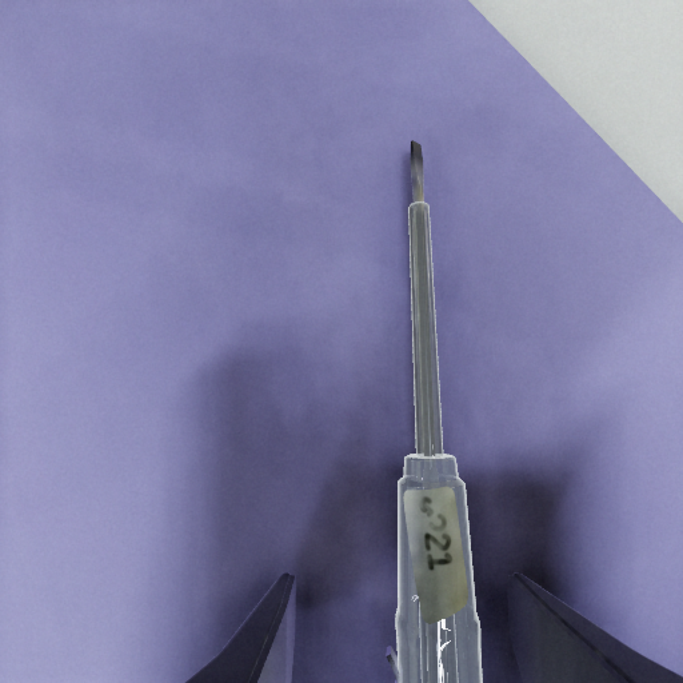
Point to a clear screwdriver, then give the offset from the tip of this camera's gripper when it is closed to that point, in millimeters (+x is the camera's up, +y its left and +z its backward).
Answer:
(430, 538), offset (17, -4, 8)

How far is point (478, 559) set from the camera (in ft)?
0.289

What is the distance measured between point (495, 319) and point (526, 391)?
0.055ft

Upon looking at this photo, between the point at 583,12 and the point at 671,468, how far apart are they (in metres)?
0.109

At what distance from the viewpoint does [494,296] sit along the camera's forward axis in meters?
0.095

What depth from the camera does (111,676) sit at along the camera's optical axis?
8.5 centimetres

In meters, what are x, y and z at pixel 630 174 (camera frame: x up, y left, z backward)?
(0.038, -0.066, -0.098)

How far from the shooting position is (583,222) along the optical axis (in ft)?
0.318

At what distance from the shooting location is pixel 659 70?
0.343ft

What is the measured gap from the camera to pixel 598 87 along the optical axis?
4.10 inches

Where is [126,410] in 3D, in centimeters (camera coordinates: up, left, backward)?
(-1.5, 4.6, -9.2)

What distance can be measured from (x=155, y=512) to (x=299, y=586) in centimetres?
3.3

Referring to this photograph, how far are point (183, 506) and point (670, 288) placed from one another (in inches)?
4.51

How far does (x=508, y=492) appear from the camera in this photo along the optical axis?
9.0cm

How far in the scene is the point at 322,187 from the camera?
98 mm
